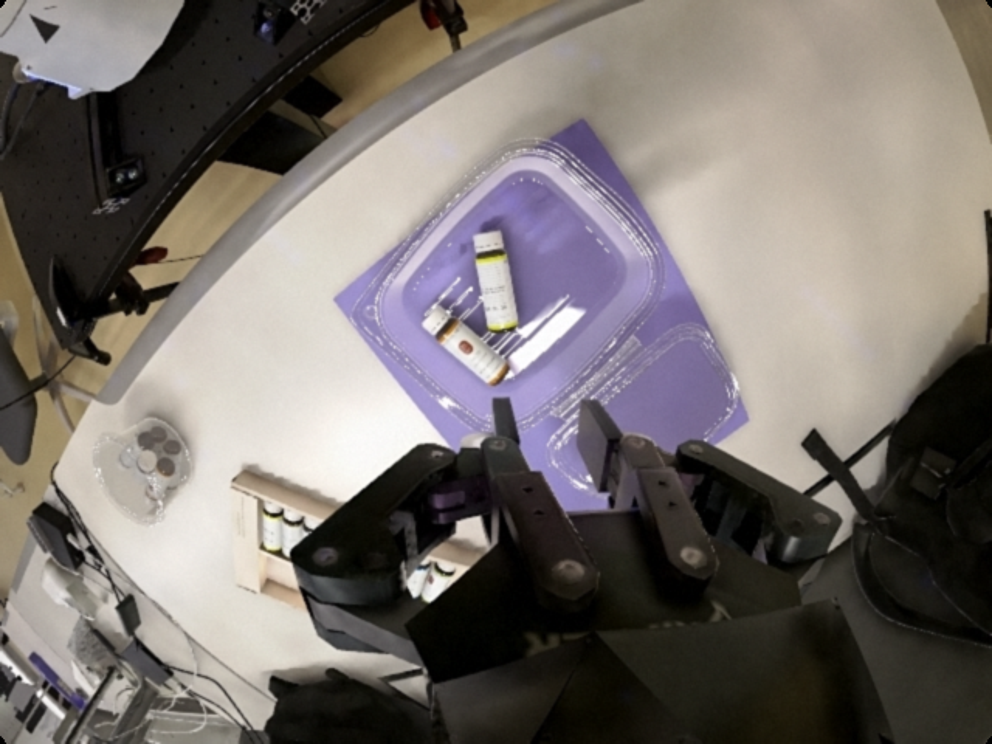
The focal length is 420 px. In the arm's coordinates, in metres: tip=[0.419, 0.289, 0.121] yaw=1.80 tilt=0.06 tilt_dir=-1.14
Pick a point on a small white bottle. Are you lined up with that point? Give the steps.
Small white bottle: pixel (492, 285)
Spot straight below the gripper: (521, 321)
Error right in the image: about -0.024 m
Error up in the image: about 0.032 m
Image right, in the arm's axes = (cos(yaw), sin(yaw)) = (cos(1.80), sin(1.80)) = (-0.227, 0.974)
Image up, in the arm's axes = (-sin(yaw), cos(yaw)) = (-0.974, -0.227)
Move = error right * image right + error up * image up = -0.024 * (-0.227, 0.974) + 0.032 * (-0.974, -0.227) = (-0.026, -0.031) m
Goal = tip + move = (0.419, 0.289) + (-0.026, -0.031) = (0.393, 0.258) m
Distance to move = sqrt((-0.026)^2 + (-0.031)^2) = 0.040 m
Lined up (within 0.02 m)? 0.040 >= 0.02, so no
